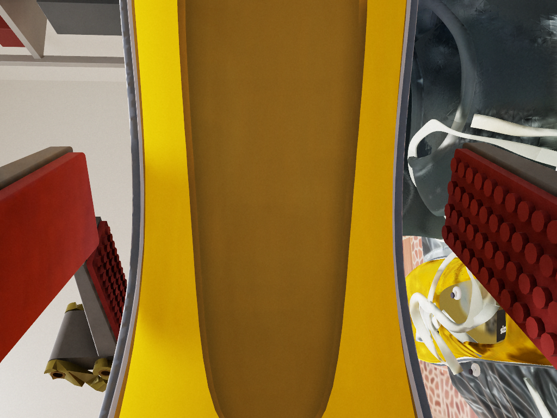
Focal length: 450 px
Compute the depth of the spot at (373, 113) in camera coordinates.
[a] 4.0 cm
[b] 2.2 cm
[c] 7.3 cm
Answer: c
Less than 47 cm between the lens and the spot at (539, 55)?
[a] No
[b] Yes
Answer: b
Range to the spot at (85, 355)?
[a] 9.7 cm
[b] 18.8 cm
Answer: b
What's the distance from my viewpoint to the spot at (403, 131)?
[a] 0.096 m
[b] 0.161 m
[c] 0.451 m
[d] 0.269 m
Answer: a
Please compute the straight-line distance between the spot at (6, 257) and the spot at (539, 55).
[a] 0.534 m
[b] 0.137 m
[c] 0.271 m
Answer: c
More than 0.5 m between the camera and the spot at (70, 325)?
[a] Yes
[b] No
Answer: b
